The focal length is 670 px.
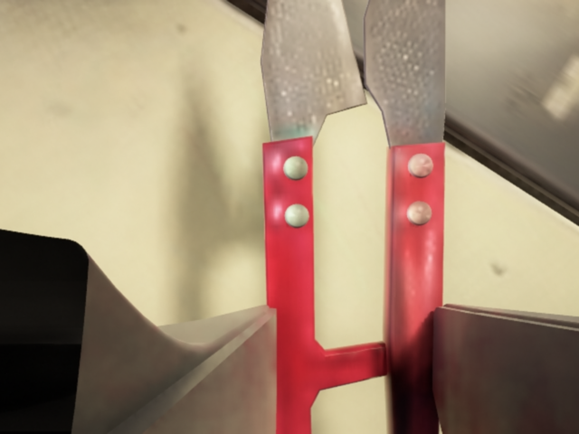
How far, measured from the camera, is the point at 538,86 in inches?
6.10

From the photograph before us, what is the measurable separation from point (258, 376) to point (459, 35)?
11.7cm

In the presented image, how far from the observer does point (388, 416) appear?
0.105 meters

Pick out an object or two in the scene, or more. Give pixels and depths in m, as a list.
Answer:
- red thread snips (309,87): 0.101 m

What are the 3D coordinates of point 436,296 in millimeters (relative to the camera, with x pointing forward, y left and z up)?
(101, -22, -12)

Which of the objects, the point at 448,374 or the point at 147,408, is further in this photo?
the point at 448,374

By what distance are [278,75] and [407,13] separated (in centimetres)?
2.1

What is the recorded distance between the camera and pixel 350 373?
104 mm

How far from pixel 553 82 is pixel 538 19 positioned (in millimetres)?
15

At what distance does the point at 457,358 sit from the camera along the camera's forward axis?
88mm

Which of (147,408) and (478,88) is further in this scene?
(478,88)

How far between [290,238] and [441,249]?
0.022 meters

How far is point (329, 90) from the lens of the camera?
10.1 centimetres

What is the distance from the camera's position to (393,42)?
10.0 cm

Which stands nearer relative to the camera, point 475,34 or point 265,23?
point 265,23

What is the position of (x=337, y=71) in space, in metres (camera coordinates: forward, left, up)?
(0.101, -0.007, 0.022)

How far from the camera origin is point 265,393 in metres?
0.071

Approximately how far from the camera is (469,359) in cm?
8.3
